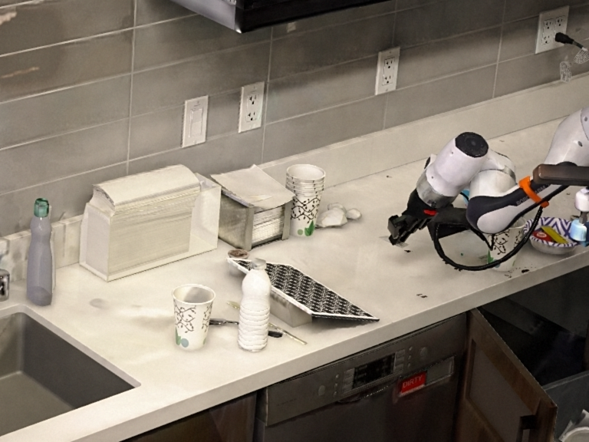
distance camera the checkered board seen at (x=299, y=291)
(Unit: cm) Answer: 417 cm
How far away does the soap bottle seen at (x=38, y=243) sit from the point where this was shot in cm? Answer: 407 cm
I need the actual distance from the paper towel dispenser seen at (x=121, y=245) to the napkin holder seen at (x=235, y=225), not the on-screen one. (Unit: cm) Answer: 31 cm
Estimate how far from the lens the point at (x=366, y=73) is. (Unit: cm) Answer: 476 cm
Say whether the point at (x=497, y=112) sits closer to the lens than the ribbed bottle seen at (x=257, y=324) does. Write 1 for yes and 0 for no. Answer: 0
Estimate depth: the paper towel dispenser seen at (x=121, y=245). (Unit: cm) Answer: 423 cm
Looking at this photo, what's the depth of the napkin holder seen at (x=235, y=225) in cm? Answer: 442 cm
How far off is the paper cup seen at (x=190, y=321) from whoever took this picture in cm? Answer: 396 cm
